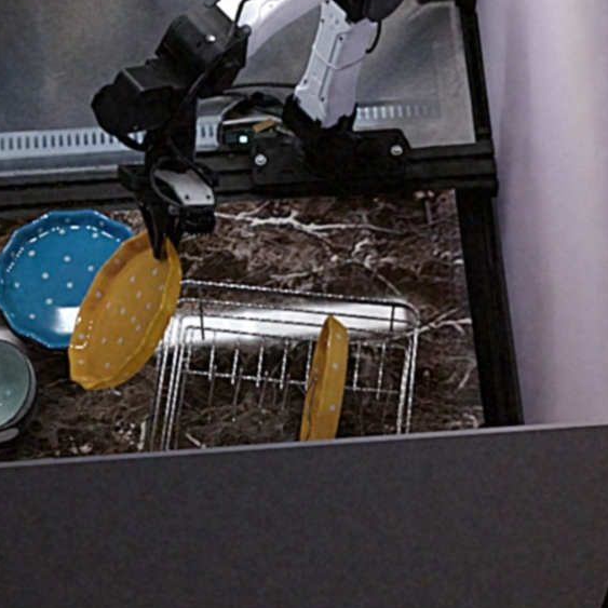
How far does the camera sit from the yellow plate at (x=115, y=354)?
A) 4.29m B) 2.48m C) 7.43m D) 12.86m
B)

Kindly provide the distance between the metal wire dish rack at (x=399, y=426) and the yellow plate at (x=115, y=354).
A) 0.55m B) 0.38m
B)

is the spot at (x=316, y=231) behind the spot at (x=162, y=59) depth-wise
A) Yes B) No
A)

